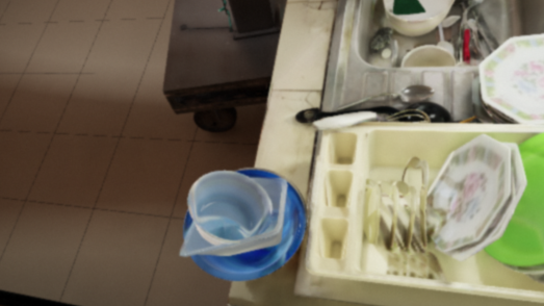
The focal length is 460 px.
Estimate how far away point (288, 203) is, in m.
0.804
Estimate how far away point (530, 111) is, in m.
0.765
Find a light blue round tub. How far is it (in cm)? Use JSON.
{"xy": [226, 196], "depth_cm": 82.2}
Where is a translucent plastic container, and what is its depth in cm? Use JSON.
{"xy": [196, 238], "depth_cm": 78.5}
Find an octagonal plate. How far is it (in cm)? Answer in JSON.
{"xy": [517, 83], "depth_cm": 79.6}
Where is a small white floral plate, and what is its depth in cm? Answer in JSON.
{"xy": [480, 168], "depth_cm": 71.8}
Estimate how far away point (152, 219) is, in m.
2.000
